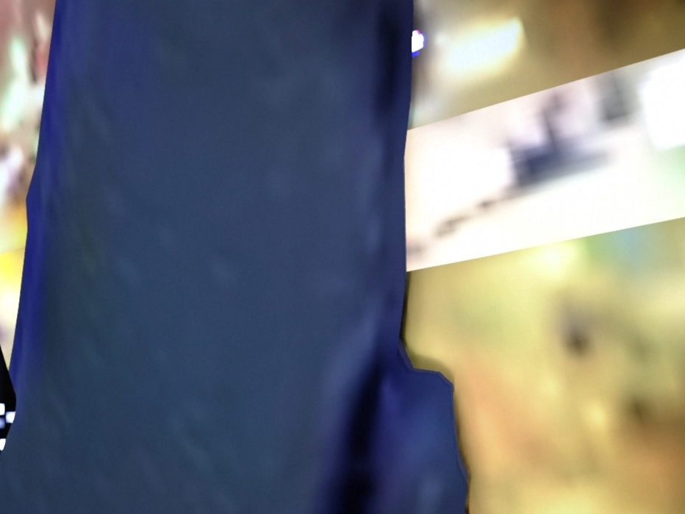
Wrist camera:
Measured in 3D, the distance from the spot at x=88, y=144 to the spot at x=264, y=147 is 70 mm.
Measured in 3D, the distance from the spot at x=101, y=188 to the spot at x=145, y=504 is 103 mm.
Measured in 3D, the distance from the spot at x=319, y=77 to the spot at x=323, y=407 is 95 mm.
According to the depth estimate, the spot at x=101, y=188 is 209 mm from the camera.
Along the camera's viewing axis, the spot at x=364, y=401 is 192 mm out.
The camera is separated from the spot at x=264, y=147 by 183 mm.
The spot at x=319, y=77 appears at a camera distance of 183 mm.
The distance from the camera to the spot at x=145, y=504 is 206 mm.
